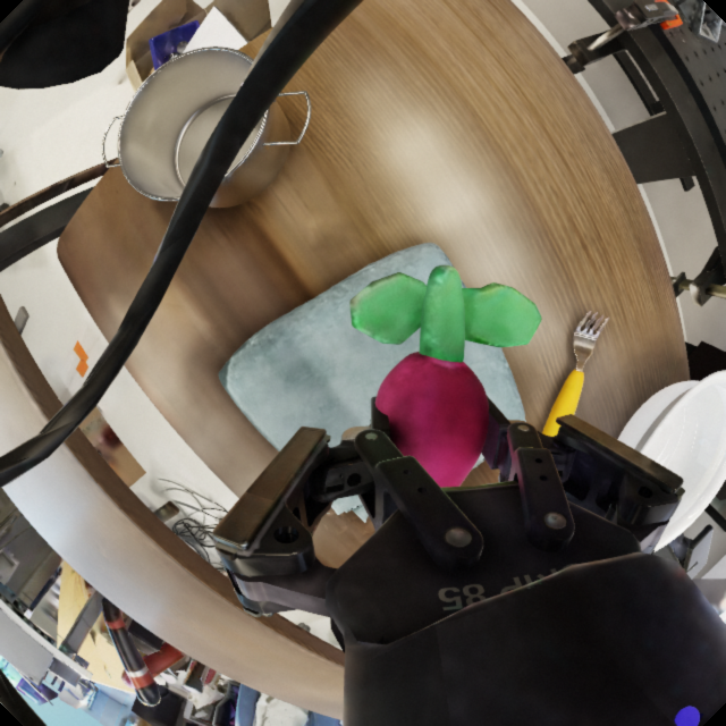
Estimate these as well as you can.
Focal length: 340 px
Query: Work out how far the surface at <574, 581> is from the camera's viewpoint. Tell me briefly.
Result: Looks like 33 millimeters.
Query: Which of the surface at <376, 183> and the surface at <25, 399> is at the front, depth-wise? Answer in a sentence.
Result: It's the surface at <25, 399>.
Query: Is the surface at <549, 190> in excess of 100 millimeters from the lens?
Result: Yes
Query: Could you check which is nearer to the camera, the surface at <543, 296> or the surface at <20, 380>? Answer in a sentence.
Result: The surface at <20, 380> is the nearer one.
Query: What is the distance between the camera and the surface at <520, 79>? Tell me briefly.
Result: Depth: 174 millimeters.
